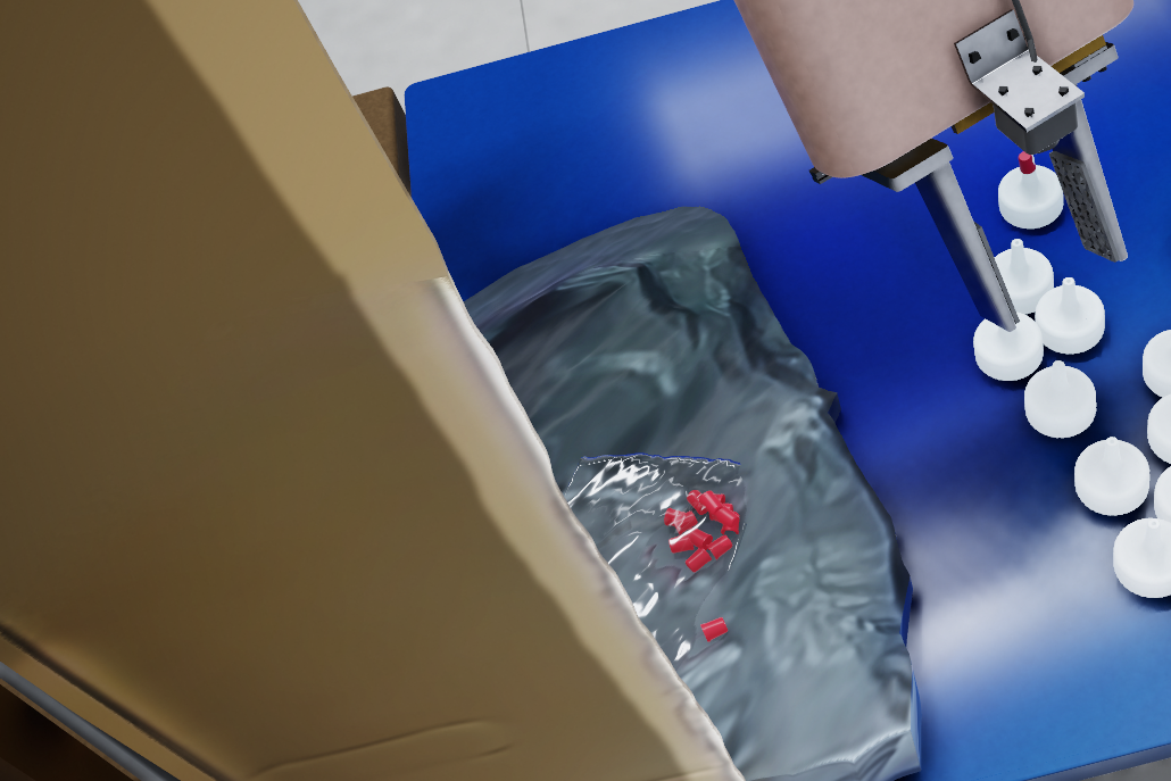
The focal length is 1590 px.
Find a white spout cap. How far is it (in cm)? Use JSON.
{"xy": [1071, 404], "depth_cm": 74.1}
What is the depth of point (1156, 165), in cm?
83.2
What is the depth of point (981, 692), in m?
0.684
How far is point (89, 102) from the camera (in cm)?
27.6
